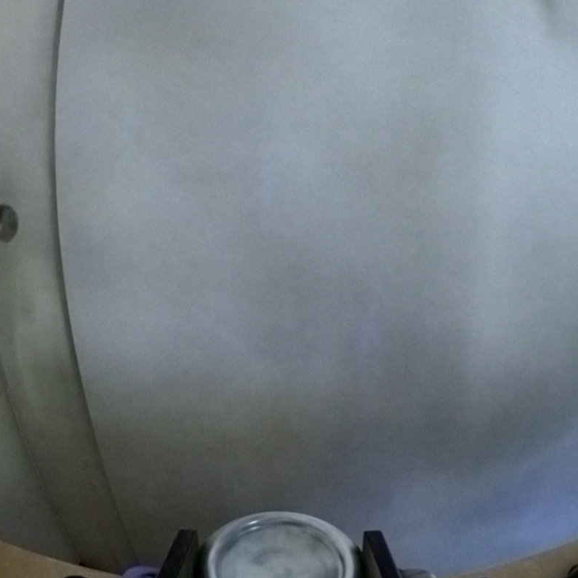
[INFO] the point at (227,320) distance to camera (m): 0.504
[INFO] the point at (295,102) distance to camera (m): 0.427
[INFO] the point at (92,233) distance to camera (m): 0.470
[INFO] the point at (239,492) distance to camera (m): 0.591
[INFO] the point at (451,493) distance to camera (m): 0.604
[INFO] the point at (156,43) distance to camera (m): 0.402
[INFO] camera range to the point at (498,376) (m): 0.535
